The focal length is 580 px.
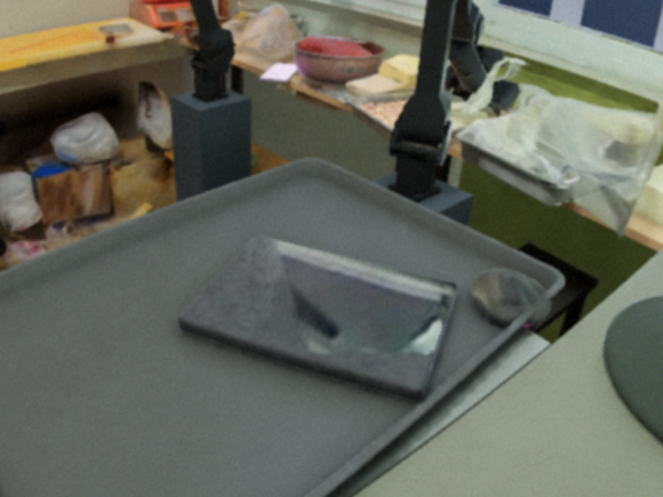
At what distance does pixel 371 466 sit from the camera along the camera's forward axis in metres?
0.42

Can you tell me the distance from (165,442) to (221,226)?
1.108 ft

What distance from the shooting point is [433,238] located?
0.71 meters

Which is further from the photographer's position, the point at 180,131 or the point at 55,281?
the point at 180,131

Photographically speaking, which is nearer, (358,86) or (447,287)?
(447,287)

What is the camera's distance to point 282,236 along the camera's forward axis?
0.70 m

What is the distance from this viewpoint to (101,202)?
199.8 cm

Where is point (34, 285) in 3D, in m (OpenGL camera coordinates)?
(-0.335, -0.042, -0.592)

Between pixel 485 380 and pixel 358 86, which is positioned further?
pixel 358 86

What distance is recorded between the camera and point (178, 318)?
1.763 ft

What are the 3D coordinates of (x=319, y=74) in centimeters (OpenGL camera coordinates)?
(-3.6, 42.7, -138.3)

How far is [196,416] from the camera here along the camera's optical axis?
0.46 meters

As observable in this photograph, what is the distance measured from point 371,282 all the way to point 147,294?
23.8 centimetres

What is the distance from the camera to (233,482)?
0.40 m

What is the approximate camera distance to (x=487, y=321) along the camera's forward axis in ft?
1.89

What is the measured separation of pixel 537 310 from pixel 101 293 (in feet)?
1.51

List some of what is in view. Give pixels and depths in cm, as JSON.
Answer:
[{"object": "translucent whitish wrapping", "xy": [585, 137], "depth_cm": 91.7}, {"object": "dark grey rectangular slab", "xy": [282, 318], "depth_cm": 54.2}, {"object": "large grey tray", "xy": [196, 471], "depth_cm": 41.1}, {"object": "metal tray", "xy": [505, 138], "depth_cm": 99.4}]

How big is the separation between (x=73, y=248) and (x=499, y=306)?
0.48m
